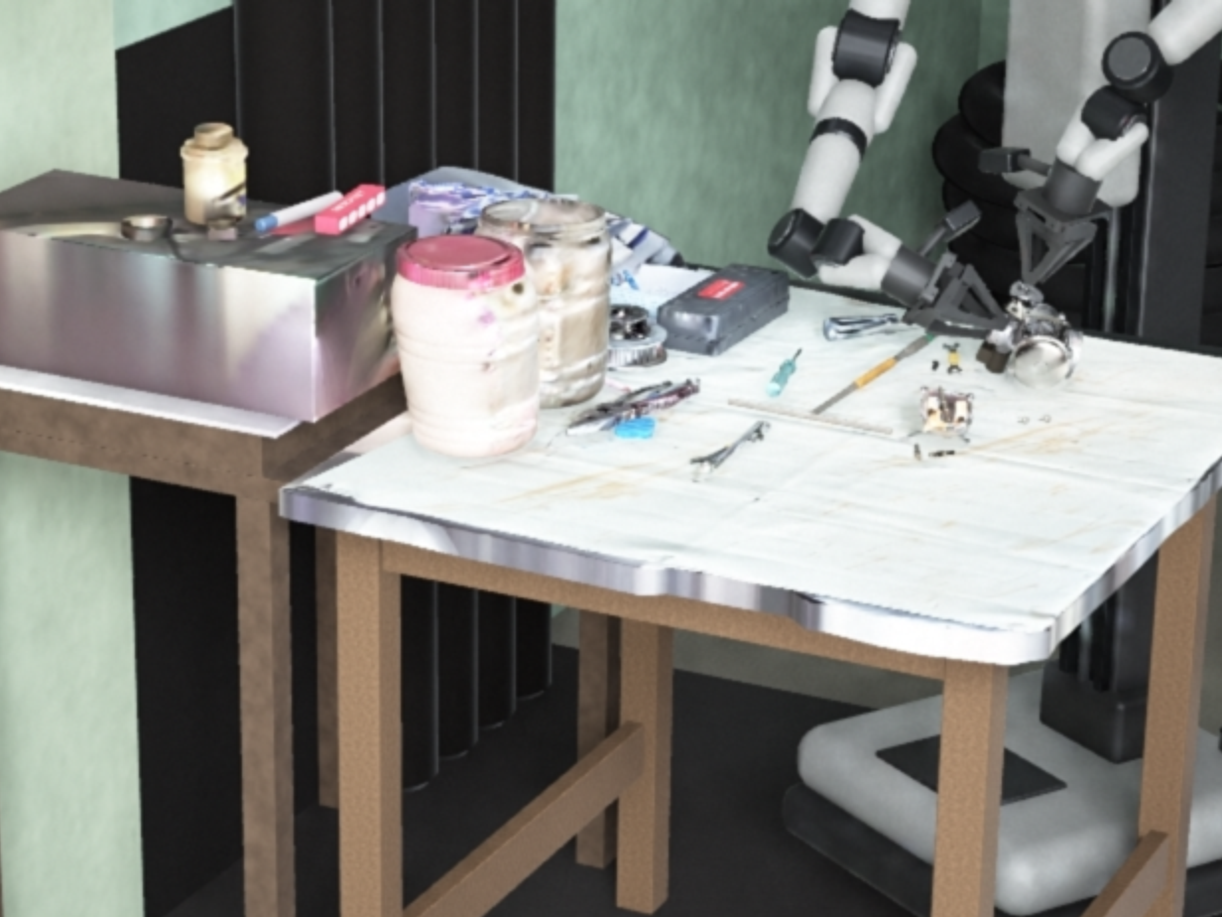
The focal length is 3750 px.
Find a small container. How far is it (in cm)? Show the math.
Location: (217, 183)
Endpoints: (214, 123), (214, 217)
Span in pixels = 217 - 123 = 94 px
Physical span ≈ 9.9 cm
Depth = focal length × physical span / span in pixels = 3750 × 9.9 / 94 = 394.9 cm
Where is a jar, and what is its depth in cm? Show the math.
Location: (459, 334)
Endpoints: (465, 290), (465, 458)
Span in pixels = 458 - 290 = 168 px
Physical span ≈ 18.1 cm
Depth = focal length × physical span / span in pixels = 3750 × 18.1 / 168 = 404.0 cm
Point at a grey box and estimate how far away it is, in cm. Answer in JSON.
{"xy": [294, 332], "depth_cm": 380.5}
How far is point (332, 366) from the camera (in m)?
3.846
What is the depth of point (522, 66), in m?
4.975
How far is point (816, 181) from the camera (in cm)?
424.2
